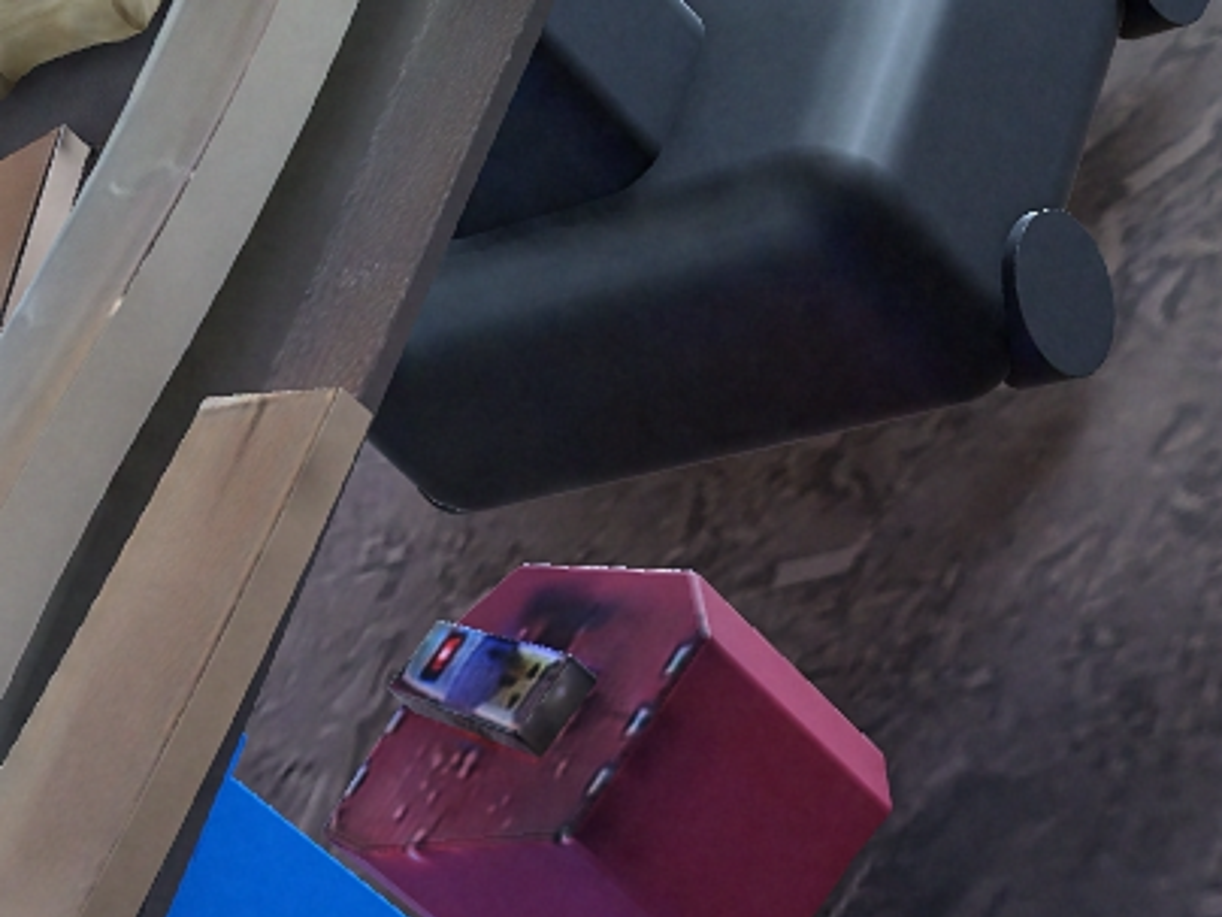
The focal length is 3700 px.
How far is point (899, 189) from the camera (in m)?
2.053
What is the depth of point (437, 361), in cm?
223.9
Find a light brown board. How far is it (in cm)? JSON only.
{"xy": [107, 770], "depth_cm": 107.2}
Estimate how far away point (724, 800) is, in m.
1.952
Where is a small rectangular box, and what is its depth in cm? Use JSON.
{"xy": [470, 685], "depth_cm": 198.7}
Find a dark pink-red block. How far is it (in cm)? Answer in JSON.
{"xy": [558, 885], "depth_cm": 194.7}
